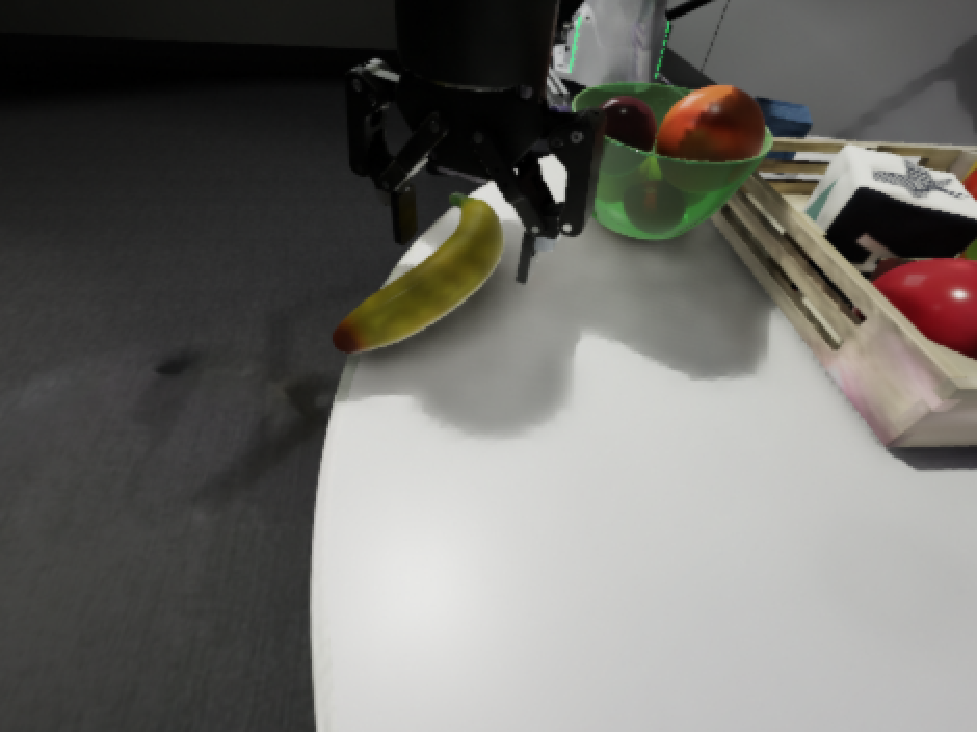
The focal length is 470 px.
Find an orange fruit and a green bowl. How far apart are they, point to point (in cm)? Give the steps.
Orange fruit: pixel (728, 129), depth ≈ 30.8 cm
Green bowl: pixel (659, 194), depth ≈ 33.4 cm
Difference in the image plane ≈ 4.8 cm
Depth difference = 33.4 − 30.8 = 2.6 cm
Straight-line distance = √(difference in the image plane² + depth difference²) = √(4.8² + 2.6²) = 5.5 cm
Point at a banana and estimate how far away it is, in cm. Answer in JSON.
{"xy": [485, 236], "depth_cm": 31.7}
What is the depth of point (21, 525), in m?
1.237
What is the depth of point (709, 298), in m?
0.348
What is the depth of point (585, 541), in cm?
21.7
